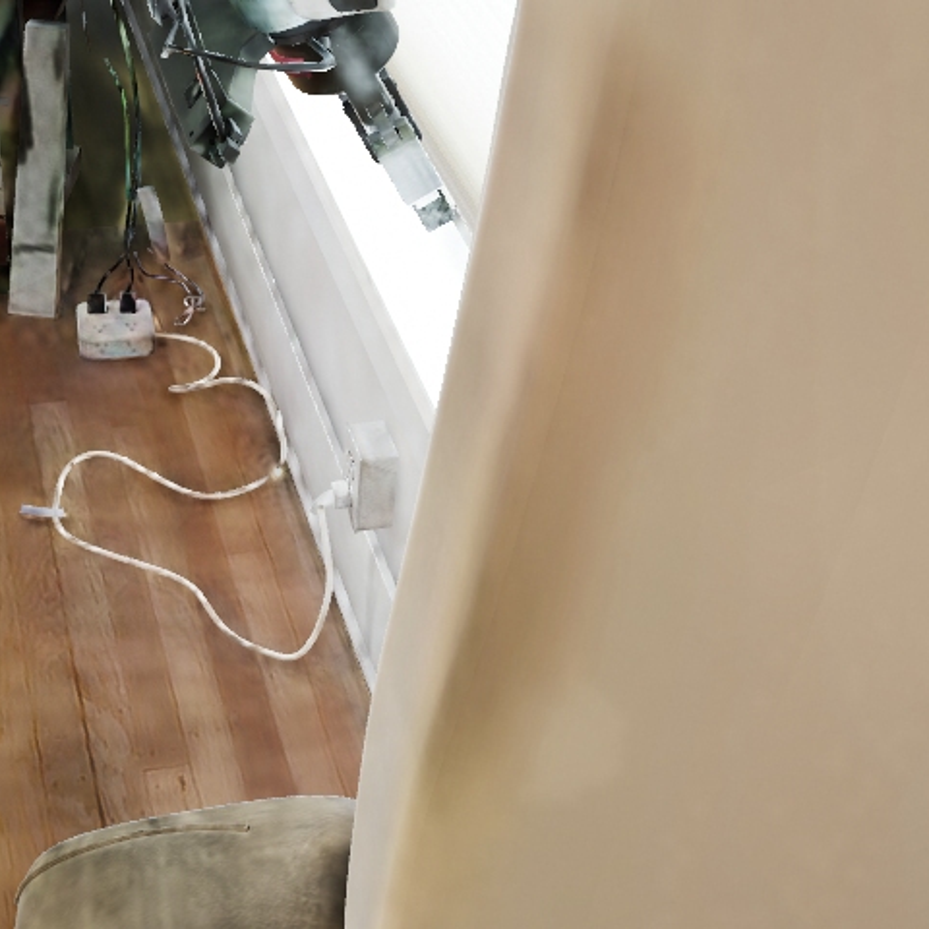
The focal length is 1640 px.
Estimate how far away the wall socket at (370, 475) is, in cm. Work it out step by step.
Physical span ≈ 12.1 cm
Edges: (370, 421), (370, 529)
Apparent span = 529 - 421 = 108 px
Depth = focal length · physical span / apparent span = 1640 · 12.1 / 108 = 183.7 cm
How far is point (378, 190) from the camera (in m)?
1.318
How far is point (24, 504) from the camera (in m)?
2.128
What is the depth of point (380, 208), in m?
1.298
